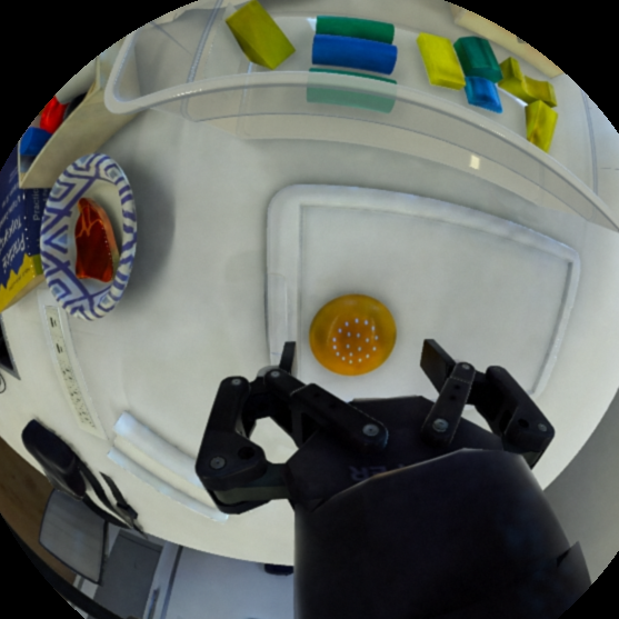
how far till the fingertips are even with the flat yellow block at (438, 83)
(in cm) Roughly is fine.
3

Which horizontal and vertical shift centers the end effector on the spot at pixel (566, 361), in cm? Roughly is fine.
right by 32, down by 5

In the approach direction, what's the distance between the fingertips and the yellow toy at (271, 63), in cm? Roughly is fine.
3

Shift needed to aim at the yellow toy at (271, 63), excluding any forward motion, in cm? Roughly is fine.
left by 6, up by 23

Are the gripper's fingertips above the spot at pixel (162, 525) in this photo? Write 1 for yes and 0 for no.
1

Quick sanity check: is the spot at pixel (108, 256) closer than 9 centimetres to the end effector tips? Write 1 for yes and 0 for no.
0

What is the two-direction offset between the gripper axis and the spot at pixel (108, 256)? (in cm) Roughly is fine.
left by 21, up by 8

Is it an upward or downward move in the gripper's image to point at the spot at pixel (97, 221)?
up

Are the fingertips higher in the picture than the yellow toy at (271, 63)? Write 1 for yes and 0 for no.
0

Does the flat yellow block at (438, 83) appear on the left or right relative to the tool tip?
right

